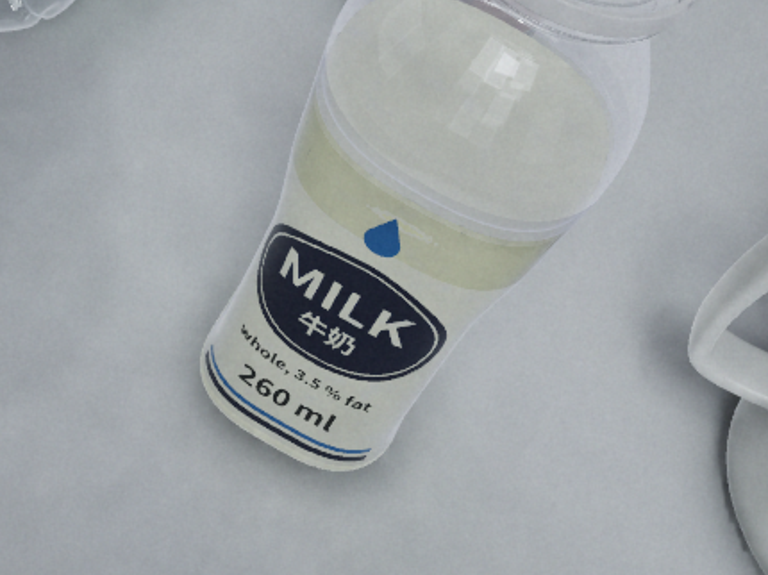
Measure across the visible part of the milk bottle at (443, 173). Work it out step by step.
Real span ≈ 4.9 cm
Endpoints: (303, 111), (571, 229)
Apparent span = √((571 - 303)² + (229 - 111)²) = 293 px
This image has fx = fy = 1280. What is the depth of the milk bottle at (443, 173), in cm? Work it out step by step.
Distance from the camera = focal length × real span / apparent span = 1280 × 4.9 / 293 = 21.4 cm
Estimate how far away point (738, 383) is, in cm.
30.0
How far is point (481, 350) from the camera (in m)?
0.321
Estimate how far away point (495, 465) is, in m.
0.304
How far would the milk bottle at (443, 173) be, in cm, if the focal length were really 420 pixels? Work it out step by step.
Distance from the camera = focal length × real span / apparent span = 420 × 4.9 / 293 = 7.0 cm
